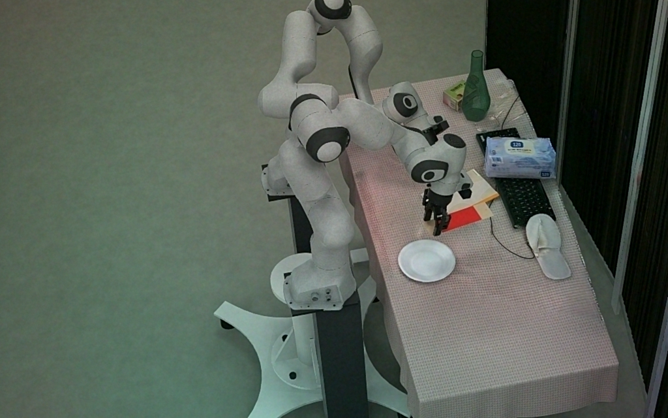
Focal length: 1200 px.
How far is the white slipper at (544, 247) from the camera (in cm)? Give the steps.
Real size ≈ 9.8 cm
Edges: (532, 251), (561, 243)
Size in the image = sqrt((561 - 532)^2 + (251 - 243)^2) = 30 px
Distance from the camera = focal length * real size / size in the image = 1200 * 9.8 / 30 = 392.0 cm
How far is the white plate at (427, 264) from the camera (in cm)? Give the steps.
Real size ≈ 17.7 cm
Edges: (397, 260), (455, 260)
Size in the image = 455 - 397 = 58 px
Distance from the camera = focal length * real size / size in the image = 1200 * 17.7 / 58 = 366.2 cm
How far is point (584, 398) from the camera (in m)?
3.50
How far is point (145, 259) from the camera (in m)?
4.82
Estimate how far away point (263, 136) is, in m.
5.28
